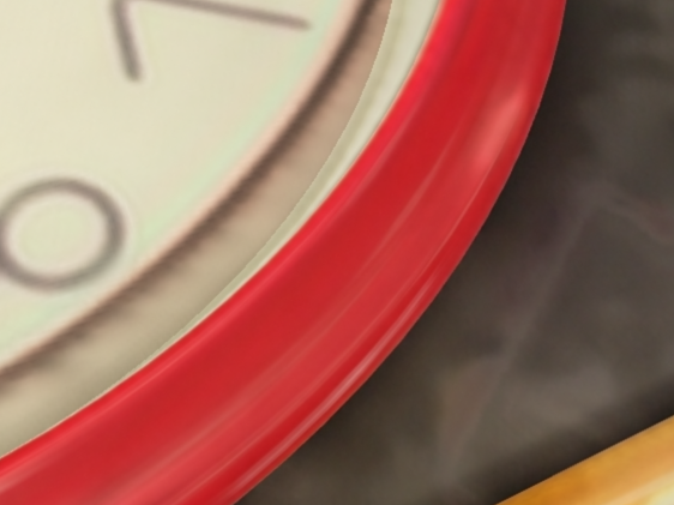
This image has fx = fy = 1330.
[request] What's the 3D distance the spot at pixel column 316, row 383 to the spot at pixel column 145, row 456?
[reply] 2.0 cm
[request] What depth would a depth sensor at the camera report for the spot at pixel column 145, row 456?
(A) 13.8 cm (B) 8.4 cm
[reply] A
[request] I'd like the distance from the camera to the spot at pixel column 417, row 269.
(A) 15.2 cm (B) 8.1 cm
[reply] A
